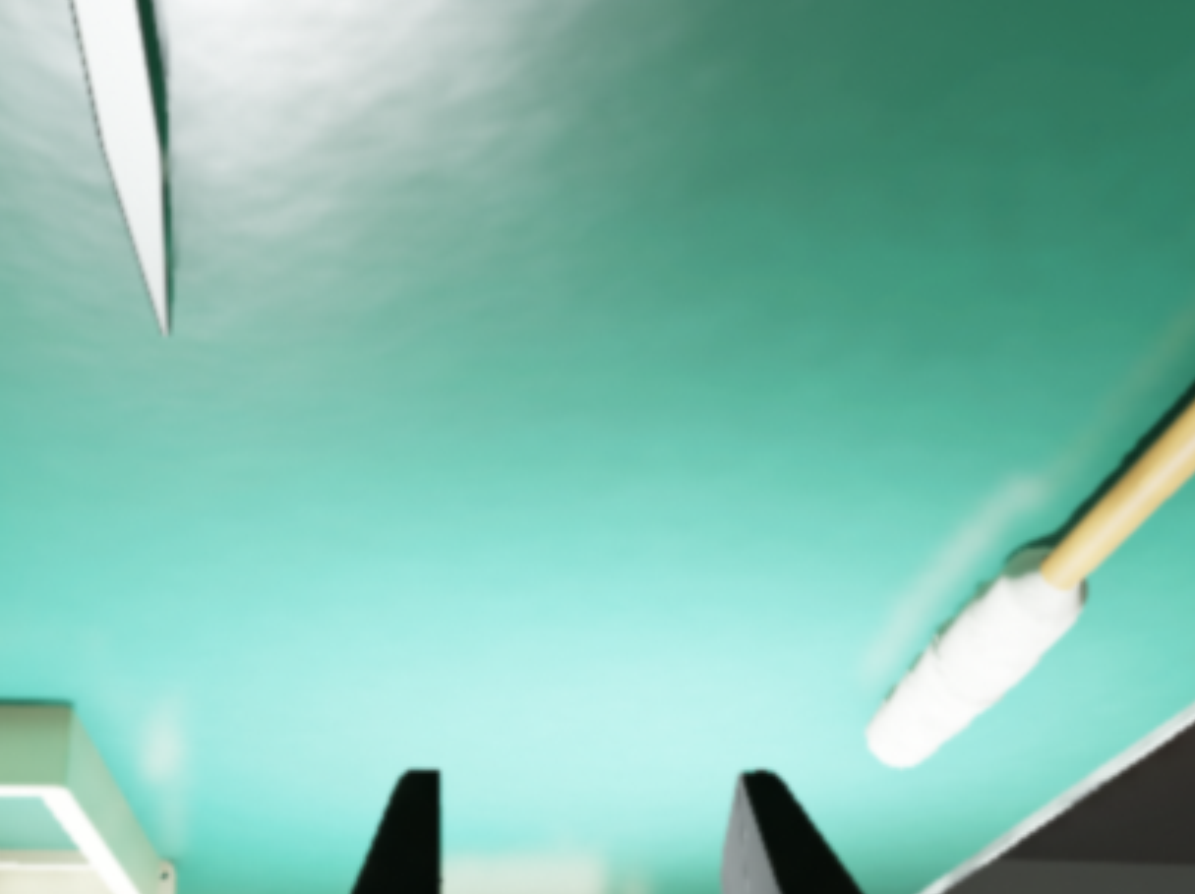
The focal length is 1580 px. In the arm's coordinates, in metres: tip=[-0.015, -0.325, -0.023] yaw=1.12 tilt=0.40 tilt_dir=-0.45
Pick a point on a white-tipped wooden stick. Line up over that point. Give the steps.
White-tipped wooden stick: at (1037, 588)
Where the gripper would land: (567, 210)
Error right in the image ≈ 0.074 m
Error up in the image ≈ -0.079 m
Image right, in the arm's axes = (cos(yaw), sin(yaw)) = (cos(1.12), sin(1.12)) = (0.436, 0.900)
Image up, in the arm's axes = (-sin(yaw), cos(yaw)) = (-0.900, 0.436)
Move = error right × image right + error up × image up = 0.074 × (0.436, 0.900) + (-0.079) × (-0.900, 0.436) = (0.103, 0.032) m
New position = tip + move = (-0.015, -0.325) + (0.103, 0.032) = (0.088, -0.293) m
Distance to move = √(0.103² + 0.032²) = 0.108 m
Lined up before the move (within 0.02 m)? 0.108 ≥ 0.02, so no
